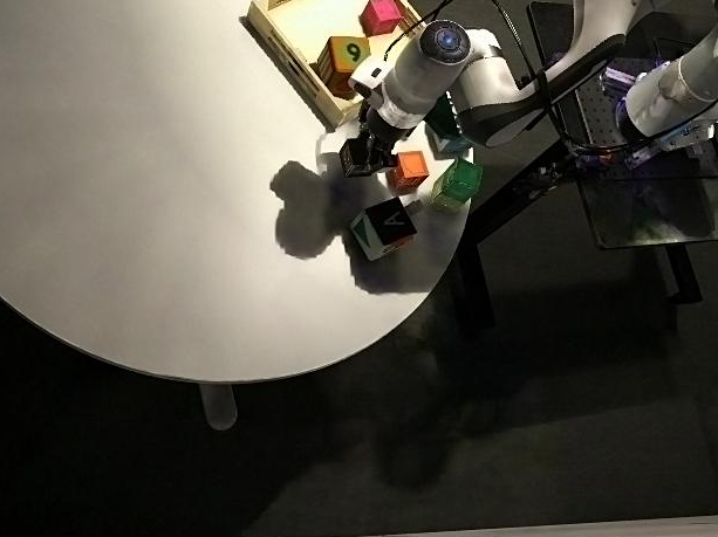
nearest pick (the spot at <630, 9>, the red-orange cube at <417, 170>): the spot at <630, 9>
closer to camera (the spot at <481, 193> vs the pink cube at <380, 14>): the pink cube at <380, 14>
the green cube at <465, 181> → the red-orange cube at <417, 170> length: 0.1 meters
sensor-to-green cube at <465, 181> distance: 1.3 meters
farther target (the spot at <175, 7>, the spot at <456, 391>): the spot at <456, 391>
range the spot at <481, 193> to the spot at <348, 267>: 1.2 meters
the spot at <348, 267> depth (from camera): 1.3 meters
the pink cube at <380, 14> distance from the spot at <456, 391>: 1.1 meters
